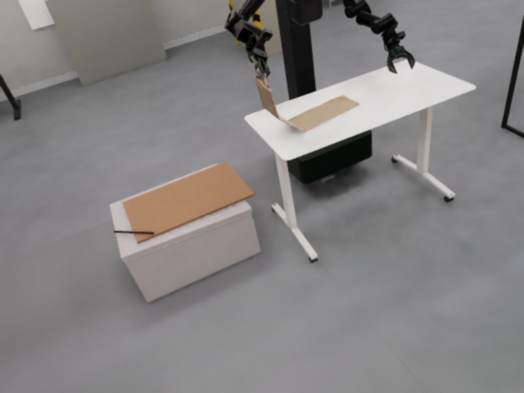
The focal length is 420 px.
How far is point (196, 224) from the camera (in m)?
2.448
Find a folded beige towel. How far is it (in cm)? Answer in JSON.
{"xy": [307, 119], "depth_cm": 235.8}
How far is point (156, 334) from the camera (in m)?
2.372
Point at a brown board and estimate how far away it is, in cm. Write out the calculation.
Position in the image: (153, 218)
Edges: (130, 223), (241, 178)
Size in pixels = √((241 - 130)² + (223 - 178)²) = 120 px
Actual size ≈ 72.8 cm
Depth = focal length · actual size / size in pixels = 420 · 72.8 / 120 = 254.8 cm
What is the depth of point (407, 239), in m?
2.614
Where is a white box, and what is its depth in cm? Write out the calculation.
Position in the image: (206, 240)
Edges: (128, 268), (256, 235)
Size in pixels = √((256 - 128)² + (268 - 235)²) = 132 px
Actual size ≈ 77.8 cm
Depth = focal length · actual size / size in pixels = 420 · 77.8 / 132 = 247.5 cm
